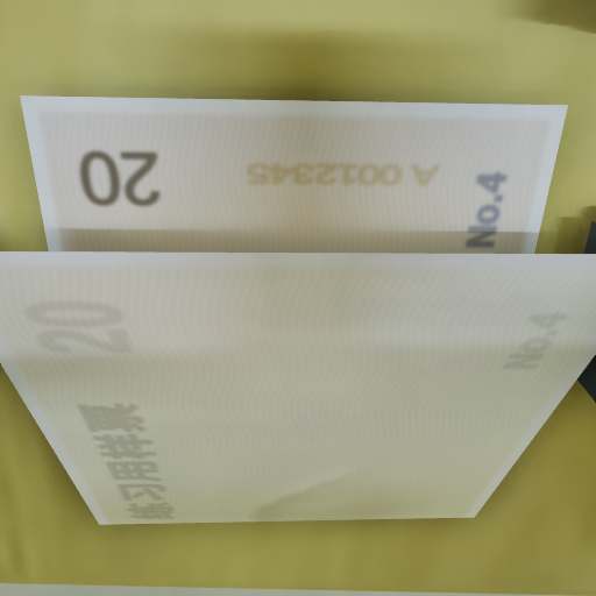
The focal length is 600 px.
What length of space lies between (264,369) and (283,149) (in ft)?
0.091

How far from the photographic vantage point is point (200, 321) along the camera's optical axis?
0.200ft

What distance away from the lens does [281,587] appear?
0.118 meters

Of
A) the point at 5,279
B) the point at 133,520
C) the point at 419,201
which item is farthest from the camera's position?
the point at 133,520

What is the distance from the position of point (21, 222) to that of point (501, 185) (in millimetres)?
64

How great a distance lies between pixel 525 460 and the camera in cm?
10.5

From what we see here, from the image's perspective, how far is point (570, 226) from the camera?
0.085 meters

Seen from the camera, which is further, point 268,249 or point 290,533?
point 290,533

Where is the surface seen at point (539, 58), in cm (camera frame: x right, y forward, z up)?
(3.0, 7.4, 3.0)

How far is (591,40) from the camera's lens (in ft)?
0.240

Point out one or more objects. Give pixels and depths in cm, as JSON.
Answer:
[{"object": "beige folded banknote", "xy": [427, 330], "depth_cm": 6.3}]

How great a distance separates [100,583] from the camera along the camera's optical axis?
0.115 m

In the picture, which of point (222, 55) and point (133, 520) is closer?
point (222, 55)

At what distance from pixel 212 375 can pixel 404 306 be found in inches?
0.93

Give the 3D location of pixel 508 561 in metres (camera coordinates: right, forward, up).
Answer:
(0.042, 0.118, -0.052)

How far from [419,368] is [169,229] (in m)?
0.037

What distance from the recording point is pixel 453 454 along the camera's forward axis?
8.7 cm

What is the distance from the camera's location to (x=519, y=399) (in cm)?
7.5
